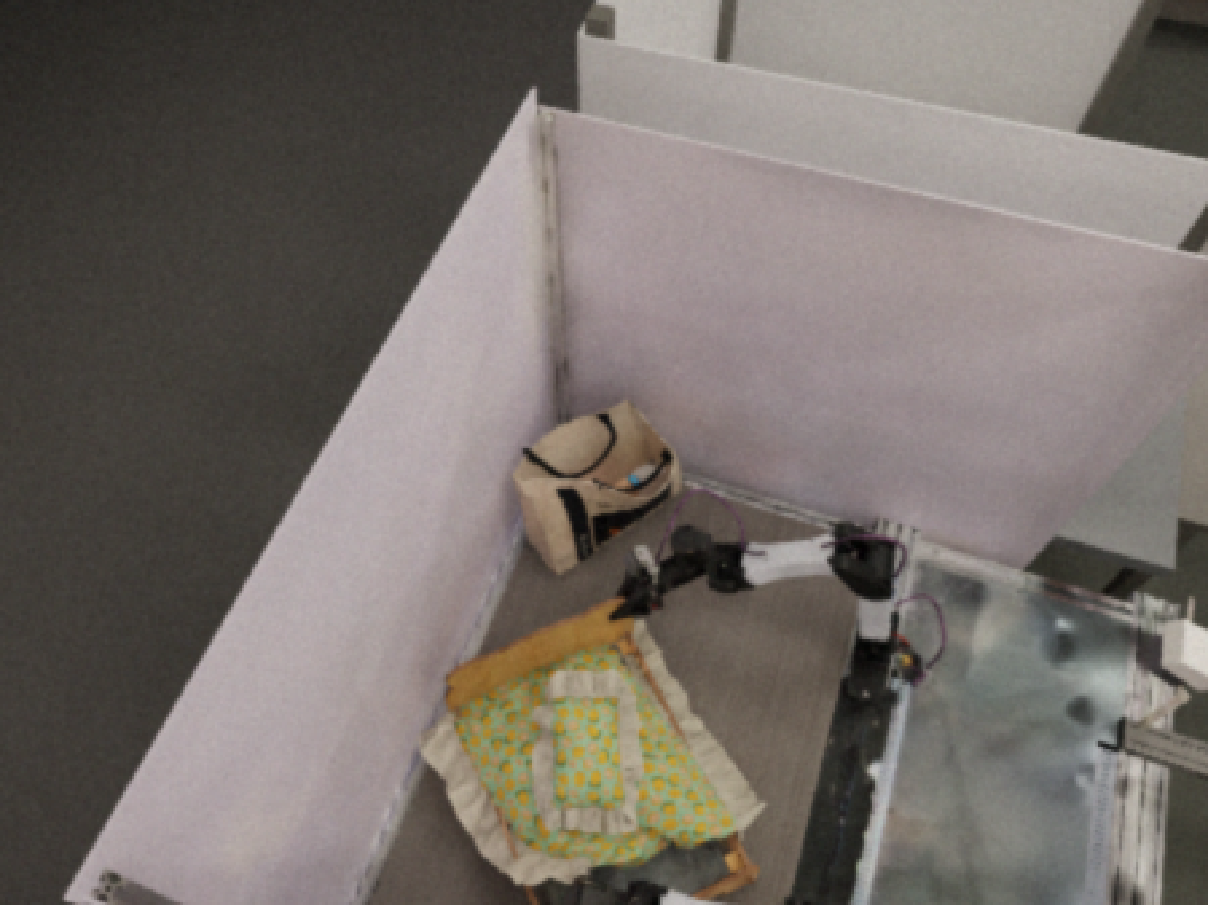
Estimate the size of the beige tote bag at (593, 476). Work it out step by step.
Actual size ~ 34.8 cm
Opposite edges: (523, 526), (657, 432)
Size in the image = sqrt((657 - 523)**2 + (526 - 432)**2) = 164 px
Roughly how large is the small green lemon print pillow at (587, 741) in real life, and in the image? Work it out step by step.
Actual size ~ 27.0 cm
Opposite edges: (587, 672), (587, 832)
Size in the image = 832 - 672 = 160 px
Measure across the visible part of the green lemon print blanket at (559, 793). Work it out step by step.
Actual size ~ 47.3 cm
Opposite edges: (472, 837), (703, 722)
Size in the image = sqrt((703 - 472)**2 + (837 - 722)**2) = 258 px
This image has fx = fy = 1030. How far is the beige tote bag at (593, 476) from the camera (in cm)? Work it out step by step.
Depth = focal length * actual size / size in the image = 1030 * 34.8 / 164 = 218.6 cm
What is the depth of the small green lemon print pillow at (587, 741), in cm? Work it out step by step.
Depth = focal length * actual size / size in the image = 1030 * 27.0 / 160 = 173.8 cm
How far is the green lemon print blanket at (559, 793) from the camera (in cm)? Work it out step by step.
Depth = focal length * actual size / size in the image = 1030 * 47.3 / 258 = 188.8 cm
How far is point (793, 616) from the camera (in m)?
2.136
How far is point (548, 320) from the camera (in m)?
2.060
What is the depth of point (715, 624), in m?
2.135
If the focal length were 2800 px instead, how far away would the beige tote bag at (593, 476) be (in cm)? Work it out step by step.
Depth = focal length * actual size / size in the image = 2800 * 34.8 / 164 = 594.1 cm
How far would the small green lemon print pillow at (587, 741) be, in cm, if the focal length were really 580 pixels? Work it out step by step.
Depth = focal length * actual size / size in the image = 580 * 27.0 / 160 = 97.9 cm
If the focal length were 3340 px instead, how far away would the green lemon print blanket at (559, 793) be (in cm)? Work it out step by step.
Depth = focal length * actual size / size in the image = 3340 * 47.3 / 258 = 612.3 cm
